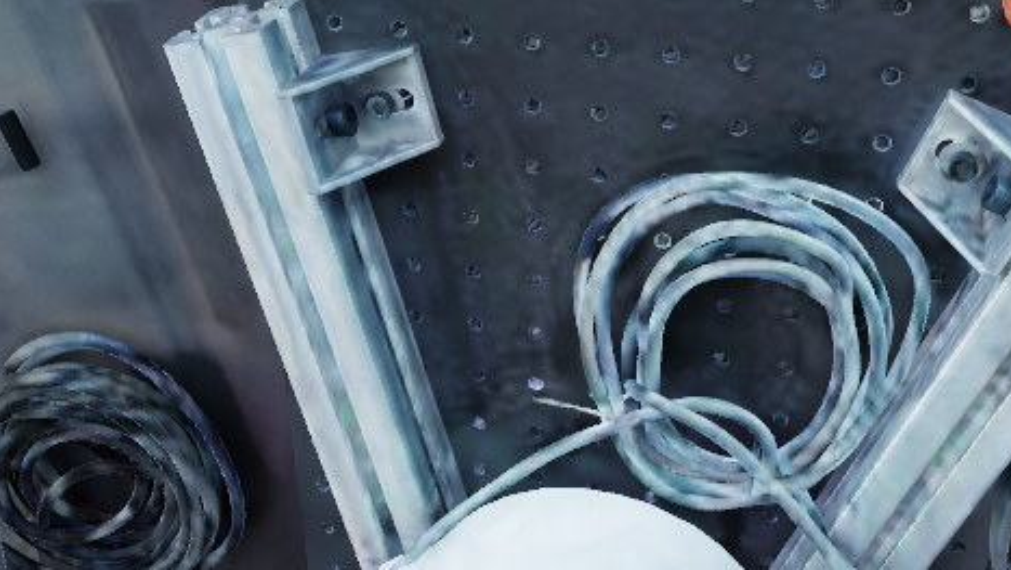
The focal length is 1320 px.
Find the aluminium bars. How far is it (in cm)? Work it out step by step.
Location: (366, 395)
Edges: (260, 303), (387, 255)
Apparent size = sqrt((387 - 260)^2 + (303 - 255)^2) = 136 px
True size: about 5.3 cm
Depth = focal length * true size / apparent size = 1320 * 5.3 / 136 = 51.4 cm
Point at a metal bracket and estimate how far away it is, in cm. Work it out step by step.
Location: (373, 87)
Edges: (292, 135), (430, 89)
Apparent size = sqrt((430 - 292)^2 + (135 - 89)^2) = 145 px
True size: about 5.3 cm
Depth = focal length * true size / apparent size = 1320 * 5.3 / 145 = 48.2 cm
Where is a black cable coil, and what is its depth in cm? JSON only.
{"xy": [130, 406], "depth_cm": 58.7}
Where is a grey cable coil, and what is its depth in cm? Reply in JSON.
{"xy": [626, 425], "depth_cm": 50.5}
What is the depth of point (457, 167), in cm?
50.8
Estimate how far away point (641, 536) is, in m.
0.494
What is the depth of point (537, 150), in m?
0.496
